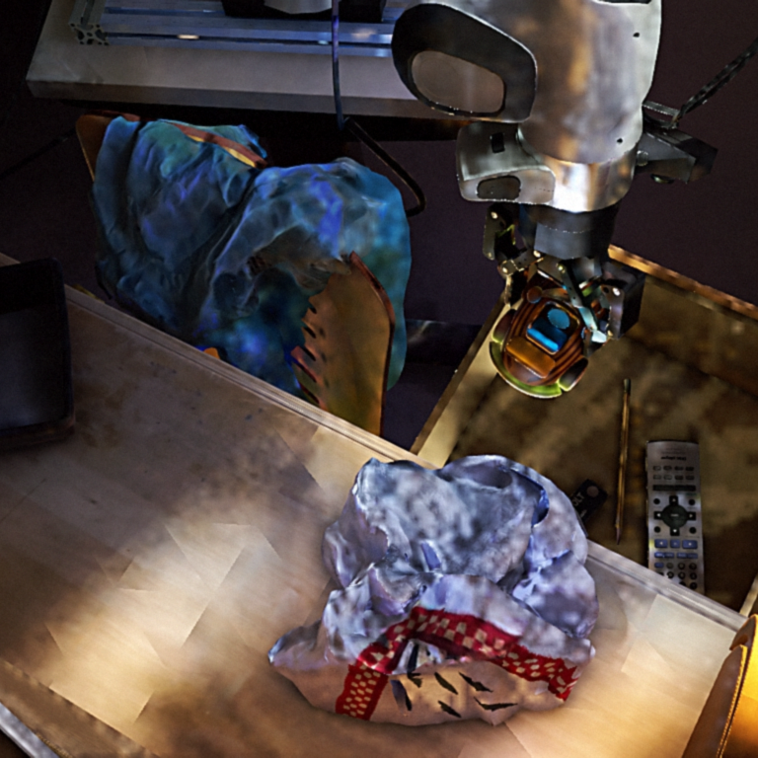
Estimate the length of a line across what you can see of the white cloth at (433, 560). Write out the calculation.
True size ≈ 19.6 cm
Endpoints: (432, 723), (435, 469)
Size in the image = √((435 − 432)² + (723 − 469)²) = 254 px
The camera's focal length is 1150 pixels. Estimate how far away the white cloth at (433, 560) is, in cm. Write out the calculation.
Distance from the camera = focal length × true size / size in the image = 1150 × 19.6 / 254 = 88.7 cm
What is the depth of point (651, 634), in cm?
89.4
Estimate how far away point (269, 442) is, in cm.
100.8
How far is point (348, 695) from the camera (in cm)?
86.8
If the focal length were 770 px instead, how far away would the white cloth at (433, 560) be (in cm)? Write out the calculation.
Distance from the camera = focal length × true size / size in the image = 770 × 19.6 / 254 = 59.4 cm
